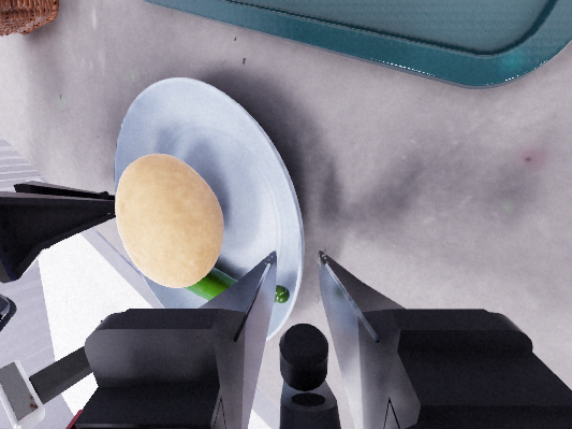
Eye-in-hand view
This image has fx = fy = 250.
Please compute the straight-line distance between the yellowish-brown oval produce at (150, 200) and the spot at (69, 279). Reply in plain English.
47.4 cm or so.
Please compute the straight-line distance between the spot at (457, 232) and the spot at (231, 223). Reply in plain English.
14.3 cm or so.
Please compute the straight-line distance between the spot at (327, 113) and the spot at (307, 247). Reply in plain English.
8.4 cm or so.
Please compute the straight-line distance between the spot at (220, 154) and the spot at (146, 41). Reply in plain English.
12.0 cm or so.
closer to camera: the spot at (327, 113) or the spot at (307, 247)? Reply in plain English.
The spot at (327, 113) is in front.
